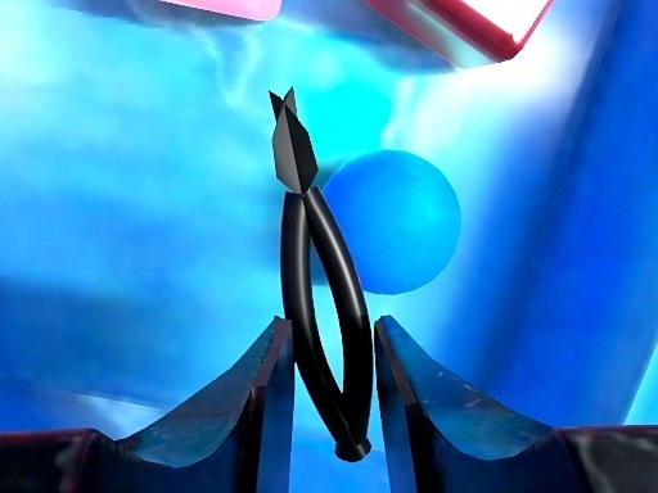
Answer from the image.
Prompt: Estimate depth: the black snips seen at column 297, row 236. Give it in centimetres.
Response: 14.2 cm

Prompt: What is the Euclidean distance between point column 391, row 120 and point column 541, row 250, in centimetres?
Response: 9.0 cm

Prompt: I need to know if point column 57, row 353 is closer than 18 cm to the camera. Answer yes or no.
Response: No

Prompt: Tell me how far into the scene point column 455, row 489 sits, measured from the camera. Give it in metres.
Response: 0.066 m

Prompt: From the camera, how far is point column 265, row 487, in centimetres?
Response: 9.1 cm

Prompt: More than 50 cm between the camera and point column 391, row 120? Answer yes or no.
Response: No

